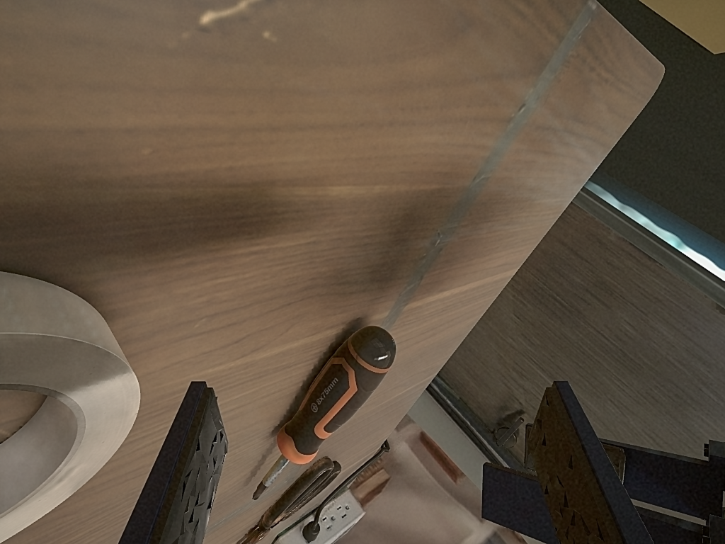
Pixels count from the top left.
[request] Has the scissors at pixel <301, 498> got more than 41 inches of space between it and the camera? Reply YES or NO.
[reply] NO.
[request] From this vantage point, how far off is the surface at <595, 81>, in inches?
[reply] 11.8
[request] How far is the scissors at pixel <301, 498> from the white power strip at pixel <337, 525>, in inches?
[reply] 7.7
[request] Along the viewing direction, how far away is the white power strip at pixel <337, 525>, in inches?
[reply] 26.1
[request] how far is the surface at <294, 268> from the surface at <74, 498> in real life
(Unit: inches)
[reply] 6.2
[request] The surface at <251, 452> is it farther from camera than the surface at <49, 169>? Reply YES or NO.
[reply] YES.
